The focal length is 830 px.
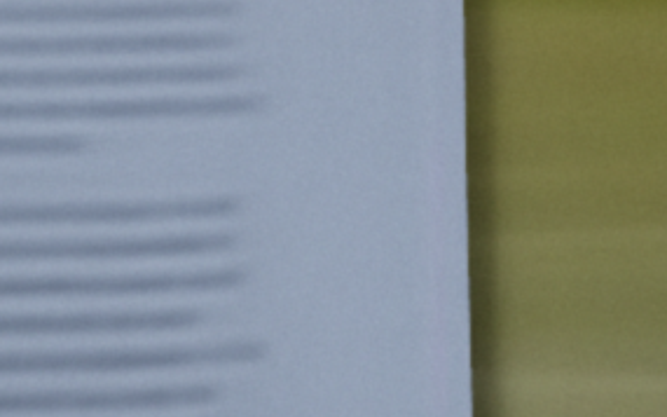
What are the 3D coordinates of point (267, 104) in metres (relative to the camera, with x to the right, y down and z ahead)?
(-0.011, -0.019, 0.155)

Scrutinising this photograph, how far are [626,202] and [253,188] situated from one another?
0.235 ft

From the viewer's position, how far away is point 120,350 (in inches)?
5.78

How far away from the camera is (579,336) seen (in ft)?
0.498

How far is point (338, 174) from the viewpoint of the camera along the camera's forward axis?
150mm

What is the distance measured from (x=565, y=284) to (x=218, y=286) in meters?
0.064

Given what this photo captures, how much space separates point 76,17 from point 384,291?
78 millimetres

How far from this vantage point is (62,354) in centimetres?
14.8

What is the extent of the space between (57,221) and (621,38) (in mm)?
114

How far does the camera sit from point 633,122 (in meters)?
0.160

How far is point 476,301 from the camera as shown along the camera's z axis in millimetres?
156

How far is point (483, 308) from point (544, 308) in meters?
0.012

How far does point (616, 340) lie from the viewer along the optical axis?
0.495 ft

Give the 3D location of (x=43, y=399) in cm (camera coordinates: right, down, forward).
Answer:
(-4.7, 3.2, 14.6)

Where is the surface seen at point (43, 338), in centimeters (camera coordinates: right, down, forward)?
(-4.8, 2.2, 14.9)

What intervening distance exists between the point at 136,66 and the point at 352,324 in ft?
0.206

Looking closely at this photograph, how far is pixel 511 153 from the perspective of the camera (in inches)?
6.36

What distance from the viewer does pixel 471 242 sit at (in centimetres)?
15.8
